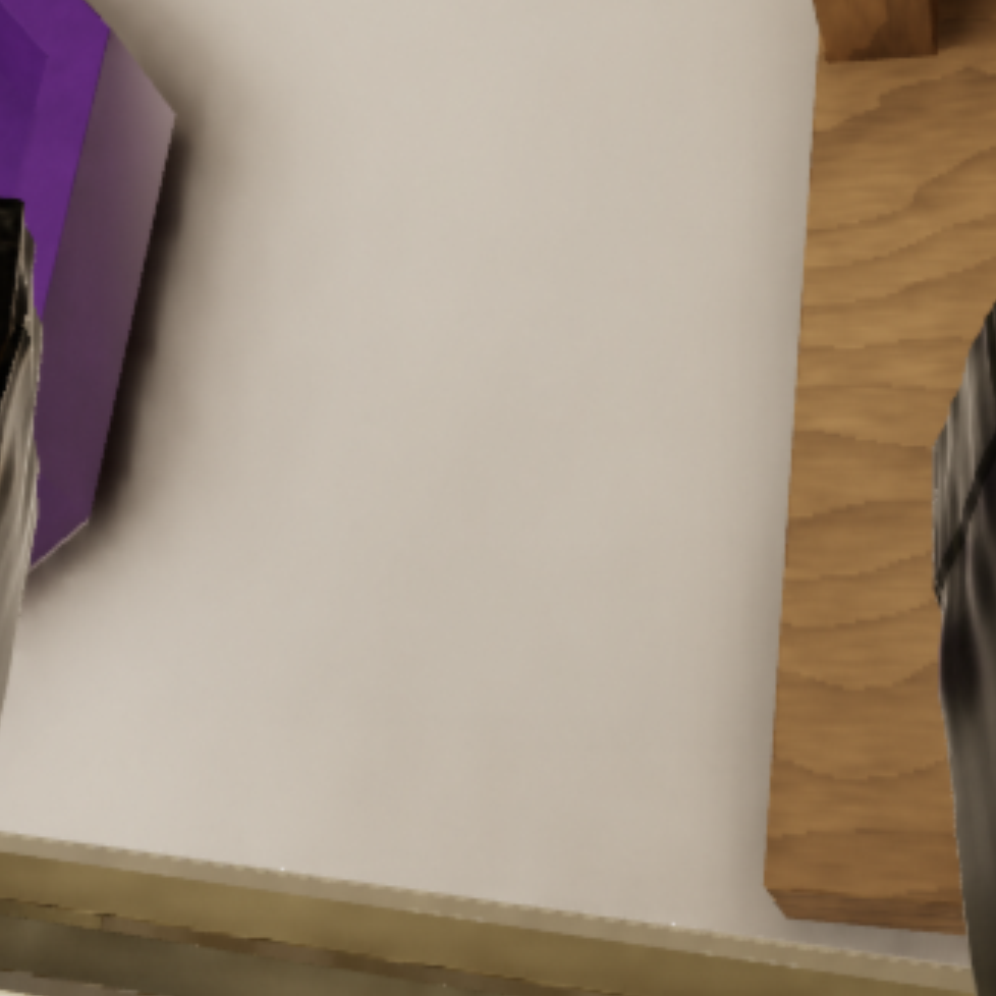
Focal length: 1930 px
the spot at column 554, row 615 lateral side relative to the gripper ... Right.
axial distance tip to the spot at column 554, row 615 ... 6.0 cm.
